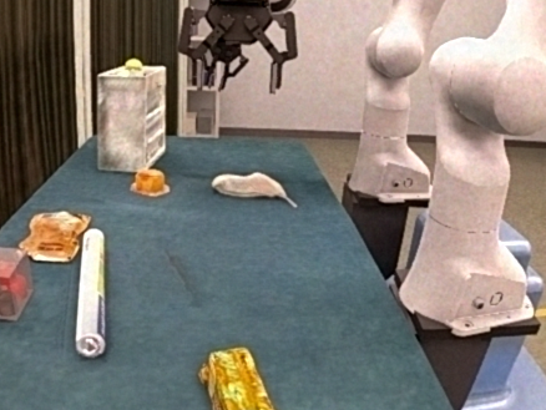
1. i need the depth for the pale cloth at column 243, row 190
About 111.3 centimetres.
2. What's the camera's distance to the spot at column 453, row 66?
Its depth is about 59.8 centimetres.
3. Determine whether the spot at column 114, row 162 or the spot at column 494, row 167 is closer to the camera.
The spot at column 494, row 167 is nearer.
